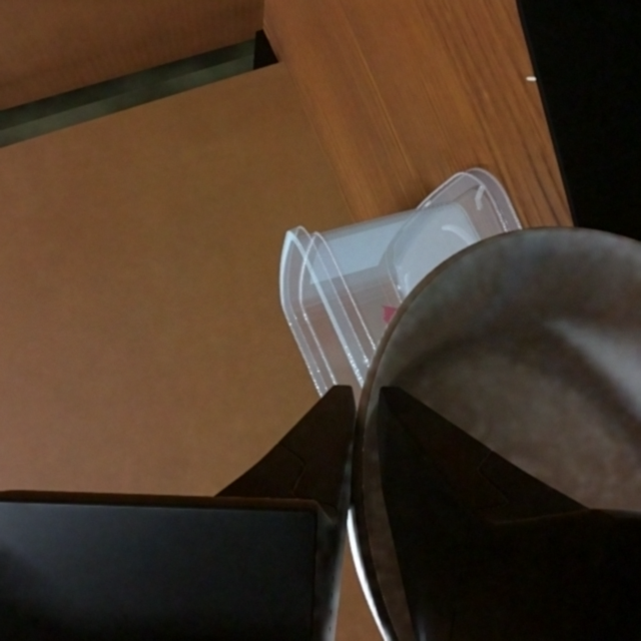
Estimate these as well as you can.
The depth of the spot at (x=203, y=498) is 0.038 m.
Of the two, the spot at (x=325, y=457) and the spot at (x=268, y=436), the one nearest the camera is the spot at (x=325, y=457).
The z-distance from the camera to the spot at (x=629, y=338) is 0.145 m.
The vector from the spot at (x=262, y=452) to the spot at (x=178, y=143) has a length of 0.312 m.
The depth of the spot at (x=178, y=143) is 0.514 m.
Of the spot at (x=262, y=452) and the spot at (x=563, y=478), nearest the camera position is the spot at (x=563, y=478).
